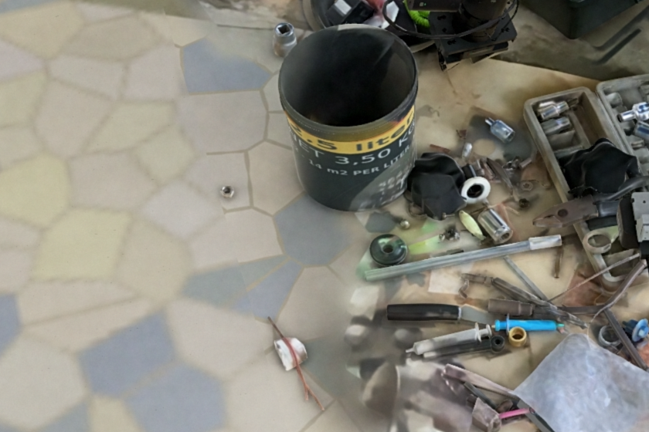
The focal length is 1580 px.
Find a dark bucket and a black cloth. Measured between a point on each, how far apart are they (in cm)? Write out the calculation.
Dark bucket: at (369, 129), depth ~ 185.2 cm
Black cloth: at (443, 179), depth ~ 195.9 cm
Gap across the image ~ 11.1 cm
Depth gap = 195.9 - 185.2 = 10.7 cm
Total distance = sqrt(gap across the image**2 + depth gap**2) = sqrt(11.1**2 + 10.7**2) = 15.4 cm
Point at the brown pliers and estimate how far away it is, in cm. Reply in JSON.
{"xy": [594, 206], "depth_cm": 191.6}
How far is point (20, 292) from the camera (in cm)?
194.0
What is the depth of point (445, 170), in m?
1.973
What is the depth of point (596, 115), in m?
2.019
